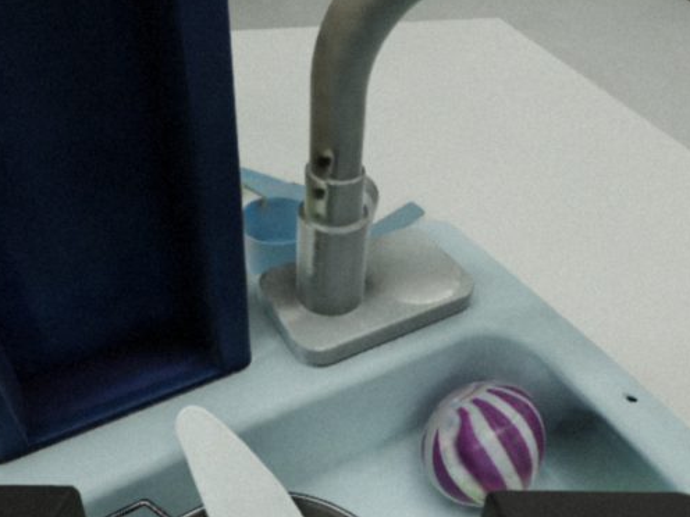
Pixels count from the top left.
### how much behind the knife at (227, 501) is point (482, 210)
Answer in a sentence.
The depth gap between the knife at (227, 501) and the farther point (482, 210) is 33.0 centimetres.

### If I'm looking through this camera, how far away is point (283, 82)? Answer in a sentence.
Seen from the camera, point (283, 82) lies at a depth of 66.8 centimetres.

### Which is farther away in this picture, point (408, 367) or point (74, 17)? Answer in a sentence.
Comparing point (74, 17) and point (408, 367), the more distant object is point (408, 367).

### How much distance separates the camera from point (612, 355)? Answer in a sentence.
The scene depth at point (612, 355) is 38.1 centimetres.

### Measure the straight-line distance from point (298, 368) to the knife at (227, 501). Answer in a sentence.
The actual distance between point (298, 368) and the knife at (227, 501) is close to 6.6 centimetres.

### What is the distance between the camera and point (146, 202)? Answer in a sentence.
Along the camera's viewing axis, point (146, 202) is 19.5 centimetres out.

### How far away does point (298, 368) sit from the point where this was shot? Answer in a sentence.
The camera is separated from point (298, 368) by 22.4 centimetres.

### Roughly how far is point (146, 202) from point (283, 82) in the actual scene? Tell me briefly.
Straight-line distance, point (146, 202) to point (283, 82): 50.9 centimetres.

